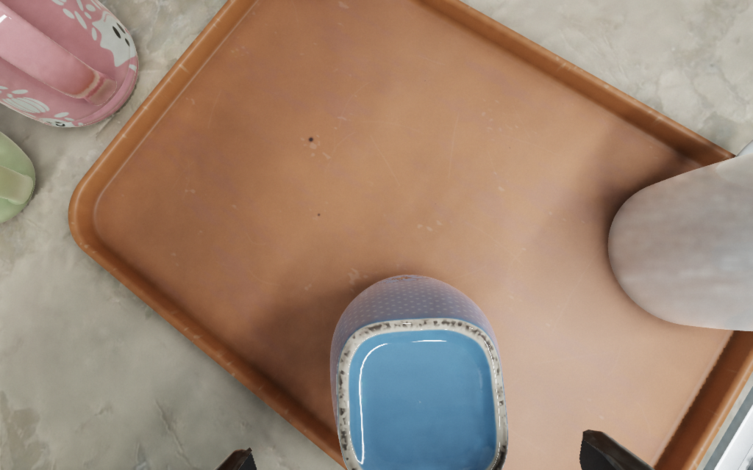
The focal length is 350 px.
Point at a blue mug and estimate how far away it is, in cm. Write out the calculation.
Location: (447, 393)
Endpoints: (330, 372), (502, 372)
Apparent size = 502 - 330 = 172 px
Real size ~ 5.3 cm
Distance from the camera = focal length * real size / apparent size = 350 * 5.3 / 172 = 10.8 cm
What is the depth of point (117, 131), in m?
0.245
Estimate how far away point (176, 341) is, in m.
0.220
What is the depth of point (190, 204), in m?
0.230
